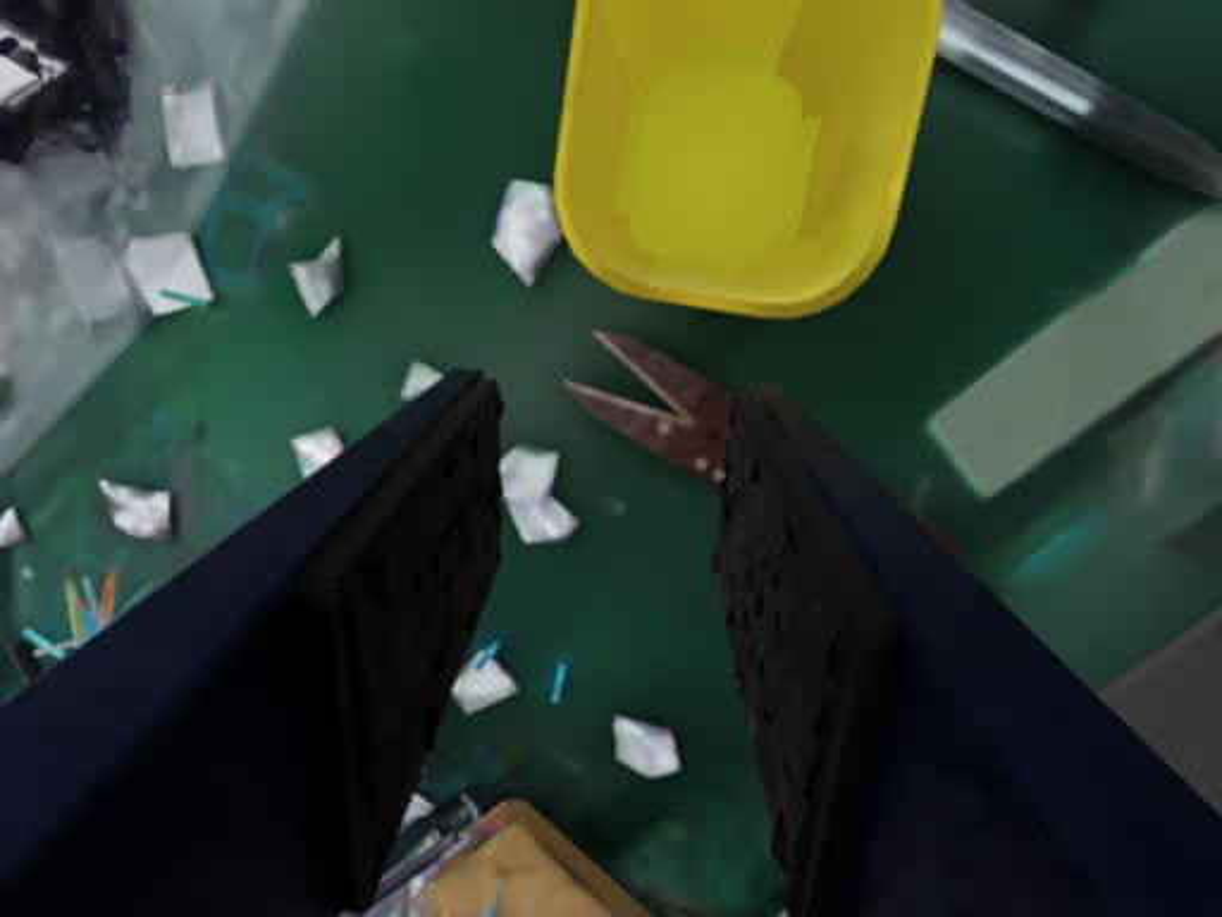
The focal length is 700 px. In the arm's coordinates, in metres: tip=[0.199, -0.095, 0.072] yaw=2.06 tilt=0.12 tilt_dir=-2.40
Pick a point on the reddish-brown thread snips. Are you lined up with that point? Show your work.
Reddish-brown thread snips: pixel (698, 423)
Spot straight below the gripper: (630, 393)
Gap right in the image ≈ 0.016 m
Gap up in the image ≈ -0.005 m
Image right, in the arm's axes = (cos(yaw), sin(yaw)) = (cos(2.06), sin(2.06)) = (-0.470, 0.883)
Image up, in the arm's axes = (-sin(yaw), cos(yaw)) = (-0.883, -0.470)
Move = gap right * image right + gap up * image up = 0.016 * (-0.470, 0.883) + (-0.005) * (-0.883, -0.470) = (-0.003, 0.016) m
New position = tip + move = (0.199, -0.095) + (-0.003, 0.016) = (0.196, -0.079) m
Length of the move = sqrt((-0.003)^2 + 0.016^2) = 0.016 m
Lined up (within 0.02 m)? 0.016 < 0.02, so yes
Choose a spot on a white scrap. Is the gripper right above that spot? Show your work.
White scrap: pixel (647, 741)
Spot straight below the gripper: (630, 393)
Gap right in the image ≈ 0.010 m
Gap up in the image ≈ -0.092 m
Image right, in the arm's axes = (cos(yaw), sin(yaw)) = (cos(2.06), sin(2.06)) = (-0.470, 0.883)
Image up, in the arm's axes = (-sin(yaw), cos(yaw)) = (-0.883, -0.470)
Move = gap right * image right + gap up * image up = 0.010 * (-0.470, 0.883) + (-0.092) * (-0.883, -0.470) = (0.077, 0.052) m
New position = tip + move = (0.199, -0.095) + (0.077, 0.052) = (0.276, -0.043) m
Length of the move = sqrt(0.077^2 + 0.052^2) = 0.093 m
Lined up (within 0.02 m)? 0.093 >= 0.02, so no
